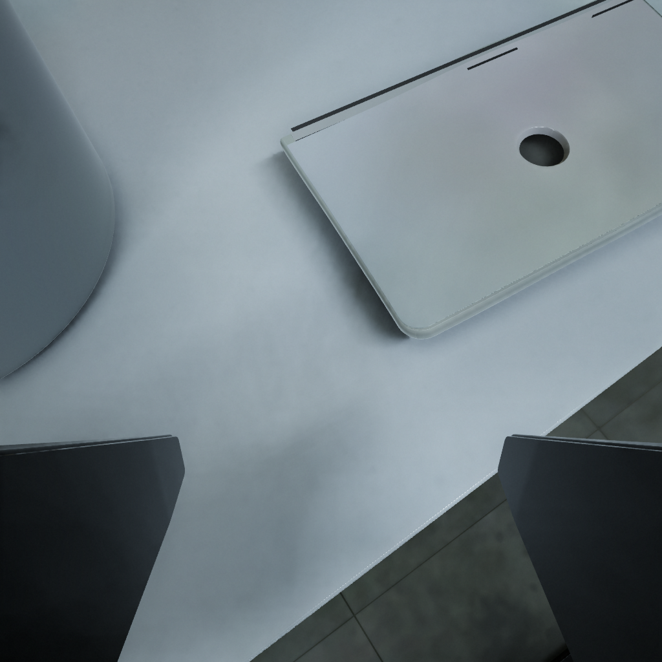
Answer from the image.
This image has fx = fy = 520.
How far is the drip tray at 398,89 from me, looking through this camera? around 0.218 m
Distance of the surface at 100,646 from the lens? around 0.082 m
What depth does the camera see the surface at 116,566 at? around 0.087 m
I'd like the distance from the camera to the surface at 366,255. around 0.190 m
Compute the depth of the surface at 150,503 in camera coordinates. around 0.100 m
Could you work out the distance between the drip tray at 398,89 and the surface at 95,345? around 0.160 m
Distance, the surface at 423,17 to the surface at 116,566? around 0.280 m
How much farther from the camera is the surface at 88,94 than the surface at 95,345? around 0.047 m
